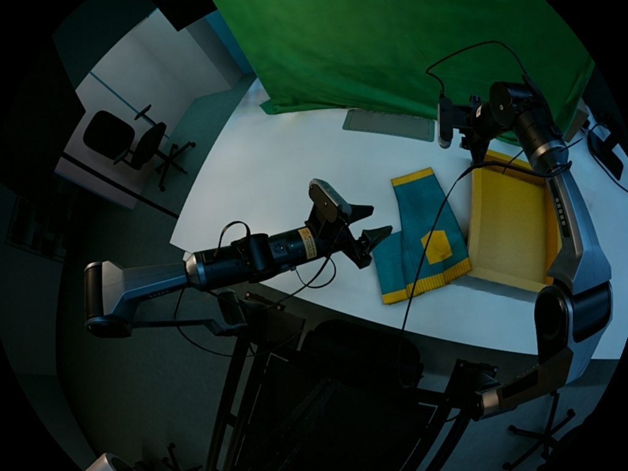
Depth-wise, of the point at [383, 210] and the point at [271, 205], the nearer is the point at [383, 210].
The actual distance between the point at [271, 205] and the point at [267, 294] is close to 0.872 m.
The distance from the camera to the point at [181, 365] minus the distance to the point at [316, 179] comes out to 1.088 m.
Comparing the point at [426, 143] with the point at [267, 294], the nearer to the camera is the point at [426, 143].
Seen from the camera, the point at [198, 219] lies at a depth of 0.755 m.
Measured point to point, the point at [181, 365] and the point at [383, 210] are 1.891 m apart.
